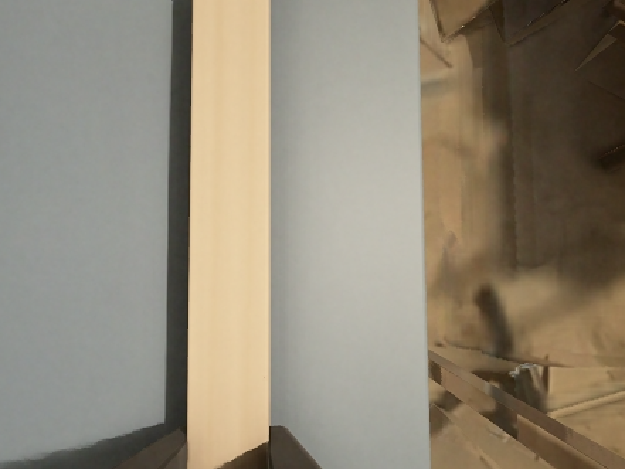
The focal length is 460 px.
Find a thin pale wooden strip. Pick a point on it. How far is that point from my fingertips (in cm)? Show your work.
Where the fingertips would meet: at (234, 457), depth ≈ 8.2 cm
Thin pale wooden strip: at (224, 27), depth ≈ 7.4 cm
Forward = object depth - fingertip depth = 7.4 - 8.2 = -0.8 cm
Right of the fingertips ≈ -0.1 cm
Down from the fingertips ≈ -7.3 cm
Straight-line distance = √(forward² + right² + down²) = √((-0.8)² + (-0.1)² + (-7.3)²) = 7.3 cm
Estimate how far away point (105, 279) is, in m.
0.100
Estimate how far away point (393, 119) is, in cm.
10.4
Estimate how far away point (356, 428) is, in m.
0.100
